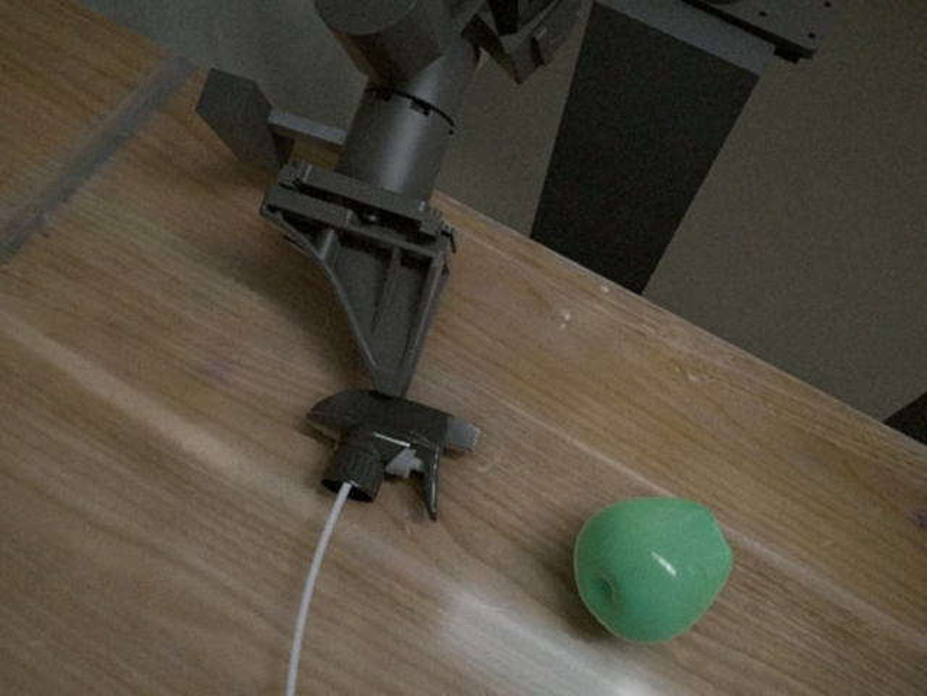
Grasp planning: width of the green toy apple at <642, 595> in cm? A rough figure will do. Return JSON. Answer: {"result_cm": 8}
i need the depth for the green toy apple at <642, 595>
Give it in cm. A rough figure will do. Return JSON. Answer: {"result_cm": 38}
How far do you reckon the green toy apple at <642, 595> is from the black spray nozzle at <371, 445> in cm? A rough figure will do. Return JSON. Answer: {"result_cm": 15}
